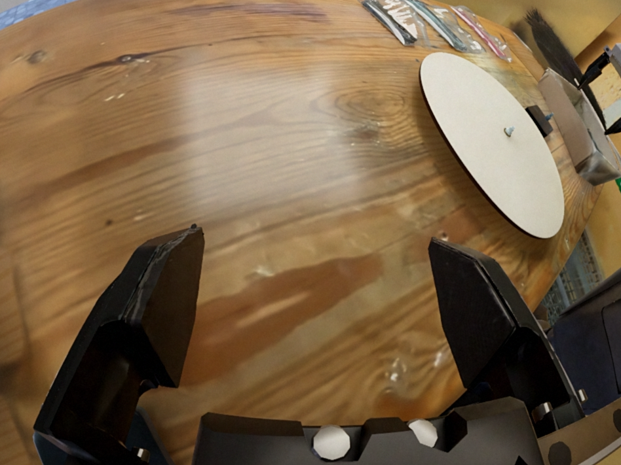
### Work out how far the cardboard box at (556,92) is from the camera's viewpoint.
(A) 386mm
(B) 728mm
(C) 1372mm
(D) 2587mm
(A)

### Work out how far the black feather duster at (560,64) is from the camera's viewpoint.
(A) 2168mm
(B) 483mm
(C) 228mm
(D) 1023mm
(B)

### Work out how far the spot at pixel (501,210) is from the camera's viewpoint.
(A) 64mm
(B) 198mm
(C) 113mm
(B)

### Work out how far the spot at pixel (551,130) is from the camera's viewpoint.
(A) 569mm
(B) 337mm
(B)

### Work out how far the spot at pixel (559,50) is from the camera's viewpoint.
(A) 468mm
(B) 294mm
(A)

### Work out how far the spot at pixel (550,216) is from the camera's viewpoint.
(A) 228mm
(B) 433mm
(A)

